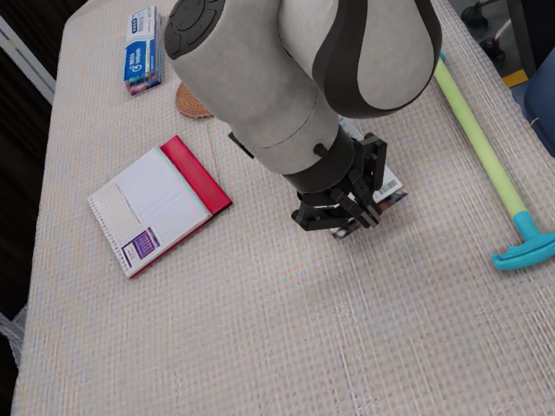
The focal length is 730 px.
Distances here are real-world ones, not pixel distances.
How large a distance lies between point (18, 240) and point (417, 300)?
1.510 m

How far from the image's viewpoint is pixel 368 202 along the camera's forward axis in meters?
0.780

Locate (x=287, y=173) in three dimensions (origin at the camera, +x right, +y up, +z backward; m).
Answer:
(0.009, 0.032, -0.675)

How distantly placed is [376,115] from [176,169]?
57.4 centimetres

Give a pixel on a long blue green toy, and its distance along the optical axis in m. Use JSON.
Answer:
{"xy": [530, 248], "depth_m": 0.734}

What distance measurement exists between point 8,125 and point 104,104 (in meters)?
0.731

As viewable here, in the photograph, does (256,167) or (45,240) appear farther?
(45,240)

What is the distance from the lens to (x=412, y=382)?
0.715m

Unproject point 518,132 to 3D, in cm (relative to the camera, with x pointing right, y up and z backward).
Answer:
(28.6, 9.0, -86.4)

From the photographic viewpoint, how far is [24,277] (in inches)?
80.52

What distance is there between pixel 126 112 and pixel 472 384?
80.1 cm

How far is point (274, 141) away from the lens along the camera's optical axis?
634 mm

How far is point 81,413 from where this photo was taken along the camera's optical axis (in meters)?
0.867

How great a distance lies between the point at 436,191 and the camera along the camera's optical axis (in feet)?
2.818

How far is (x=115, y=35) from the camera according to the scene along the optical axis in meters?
1.469

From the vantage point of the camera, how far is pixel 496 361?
69.3cm

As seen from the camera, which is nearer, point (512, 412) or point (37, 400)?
point (512, 412)
